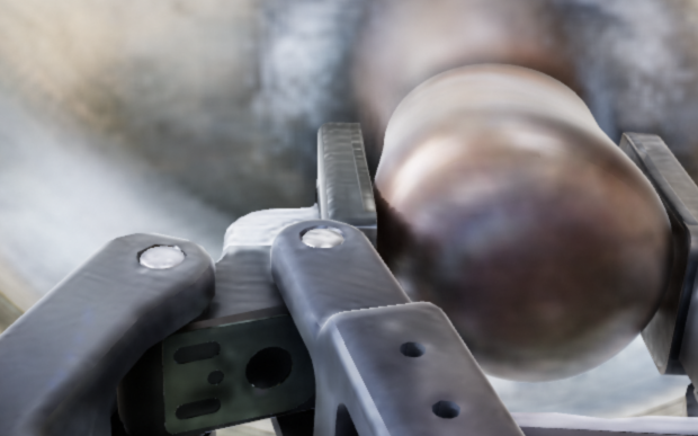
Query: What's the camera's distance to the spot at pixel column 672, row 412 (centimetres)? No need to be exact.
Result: 26 cm
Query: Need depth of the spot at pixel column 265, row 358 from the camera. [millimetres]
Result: 119 mm
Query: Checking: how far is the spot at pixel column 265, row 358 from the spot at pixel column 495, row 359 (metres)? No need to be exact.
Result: 0.04 m
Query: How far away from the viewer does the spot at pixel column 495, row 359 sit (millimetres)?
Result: 140 mm
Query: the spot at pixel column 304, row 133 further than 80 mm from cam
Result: yes
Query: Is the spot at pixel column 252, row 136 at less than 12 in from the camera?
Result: yes
